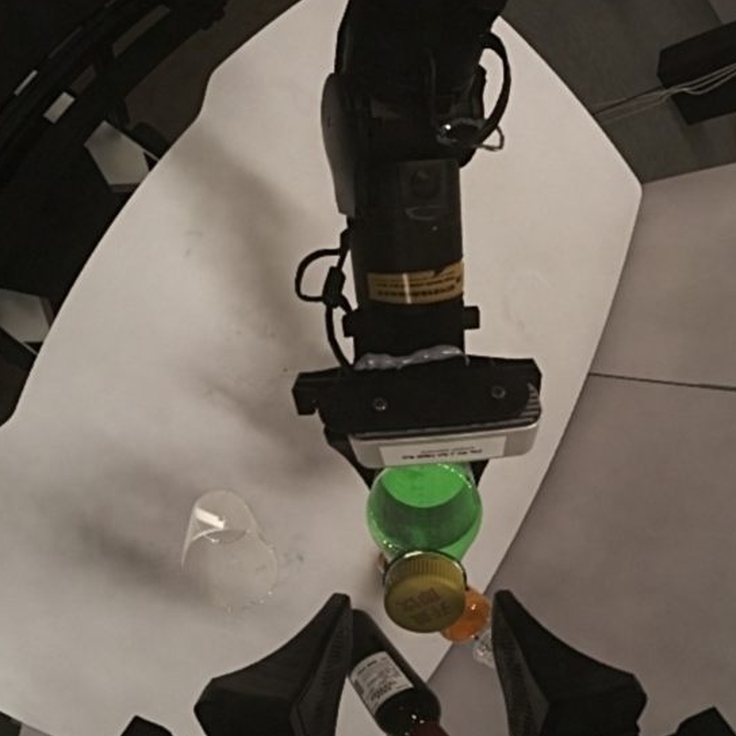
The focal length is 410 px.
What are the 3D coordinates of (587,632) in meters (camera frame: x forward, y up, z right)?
(0.331, -0.297, 0.226)

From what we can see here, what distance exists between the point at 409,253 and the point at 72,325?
0.30 m

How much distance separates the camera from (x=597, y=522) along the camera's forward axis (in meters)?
0.40

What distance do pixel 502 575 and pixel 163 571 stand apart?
0.41 metres

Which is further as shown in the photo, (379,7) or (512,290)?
(512,290)

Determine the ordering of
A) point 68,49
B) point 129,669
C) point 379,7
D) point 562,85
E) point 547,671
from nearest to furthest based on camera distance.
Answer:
point 547,671 → point 379,7 → point 68,49 → point 129,669 → point 562,85

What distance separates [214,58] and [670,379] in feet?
4.51

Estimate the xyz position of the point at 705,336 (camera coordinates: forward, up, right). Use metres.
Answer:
(0.372, 0.031, 0.411)

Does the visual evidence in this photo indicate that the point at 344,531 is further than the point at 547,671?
Yes

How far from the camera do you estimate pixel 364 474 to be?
0.26m

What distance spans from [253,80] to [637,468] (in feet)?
1.94

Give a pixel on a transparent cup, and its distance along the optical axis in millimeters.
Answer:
[237,582], 293 millimeters

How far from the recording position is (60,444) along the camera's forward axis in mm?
285

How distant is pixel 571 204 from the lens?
489mm

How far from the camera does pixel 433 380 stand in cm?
15.3

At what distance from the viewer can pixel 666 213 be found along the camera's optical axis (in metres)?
0.50

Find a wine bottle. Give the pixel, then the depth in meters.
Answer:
(397, 702), 0.263 meters

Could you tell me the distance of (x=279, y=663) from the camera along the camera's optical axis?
8.5 centimetres

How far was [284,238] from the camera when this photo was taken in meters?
0.35
